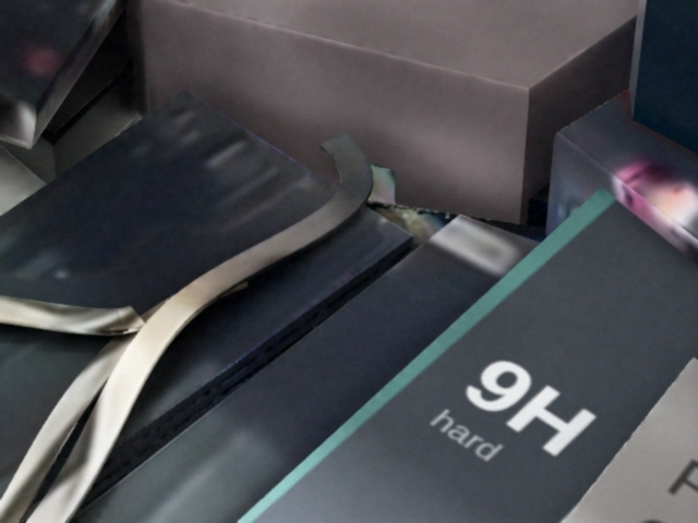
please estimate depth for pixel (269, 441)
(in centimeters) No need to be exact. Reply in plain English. In this image, the depth of pixel (269, 441) is roughly 48 centimeters.
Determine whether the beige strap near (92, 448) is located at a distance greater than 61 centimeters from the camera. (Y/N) N.
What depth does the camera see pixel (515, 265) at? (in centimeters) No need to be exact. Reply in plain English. Pixel (515, 265) has a depth from the camera of 52 centimeters.
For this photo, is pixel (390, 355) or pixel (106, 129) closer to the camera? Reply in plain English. Weighing pixel (390, 355) against pixel (106, 129) for camera distance, the nearer is pixel (390, 355).
